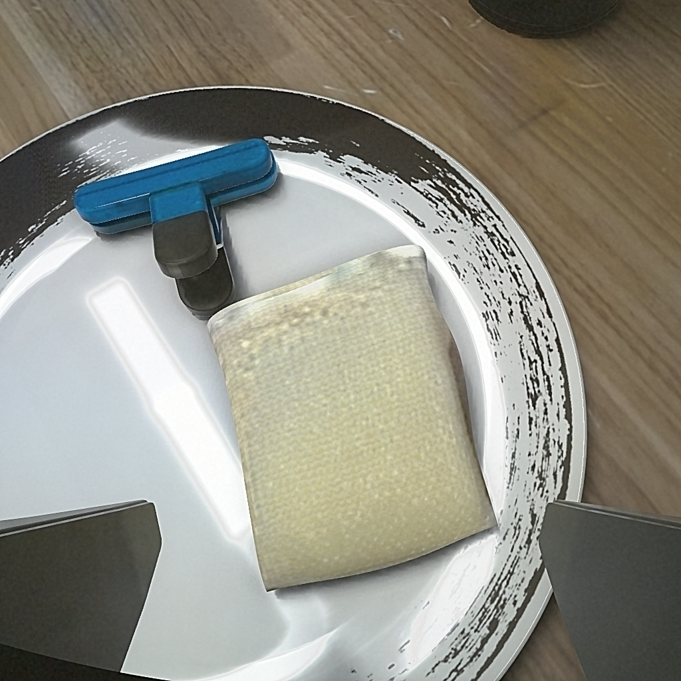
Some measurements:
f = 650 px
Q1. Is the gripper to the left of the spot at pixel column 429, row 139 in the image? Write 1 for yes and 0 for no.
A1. 1

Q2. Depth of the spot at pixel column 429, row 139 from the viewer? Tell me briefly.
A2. 282 mm, roughly.

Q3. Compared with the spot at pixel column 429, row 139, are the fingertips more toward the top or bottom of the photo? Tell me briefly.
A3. The fingertips are nearer the bottom of the photo than the spot at pixel column 429, row 139.

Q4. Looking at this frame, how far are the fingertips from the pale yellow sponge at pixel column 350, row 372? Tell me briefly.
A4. The pale yellow sponge is 92 mm away.

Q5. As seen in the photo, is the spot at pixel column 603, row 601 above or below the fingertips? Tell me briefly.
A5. The spot at pixel column 603, row 601 appears below the fingertips in the photo.

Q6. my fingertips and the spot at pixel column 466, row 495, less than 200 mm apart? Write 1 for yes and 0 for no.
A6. 1

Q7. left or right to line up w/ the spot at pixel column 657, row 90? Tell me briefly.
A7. Right!

